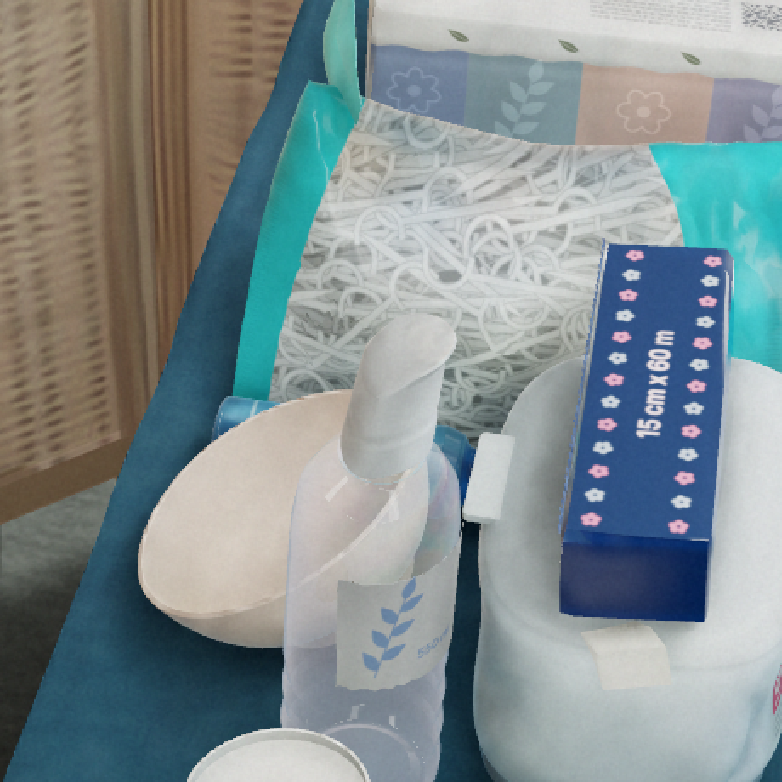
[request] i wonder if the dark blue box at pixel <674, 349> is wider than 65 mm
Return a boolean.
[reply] false
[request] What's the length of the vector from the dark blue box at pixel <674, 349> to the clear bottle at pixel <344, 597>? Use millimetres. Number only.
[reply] 144
